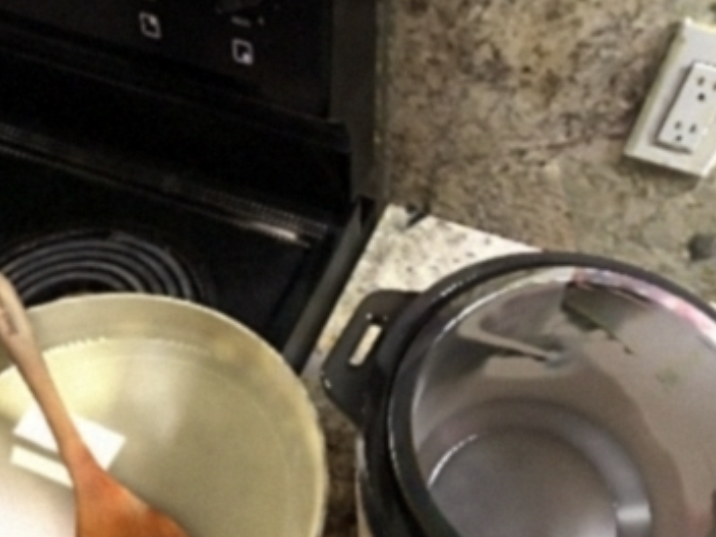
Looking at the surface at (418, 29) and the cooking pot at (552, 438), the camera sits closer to the cooking pot at (552, 438).
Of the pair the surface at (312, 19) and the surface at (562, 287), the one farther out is the surface at (312, 19).
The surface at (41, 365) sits 0.42 meters from the camera.
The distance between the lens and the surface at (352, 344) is 0.34 meters.
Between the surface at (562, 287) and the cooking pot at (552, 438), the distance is 0.17 meters.
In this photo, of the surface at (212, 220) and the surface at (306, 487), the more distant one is the surface at (212, 220).
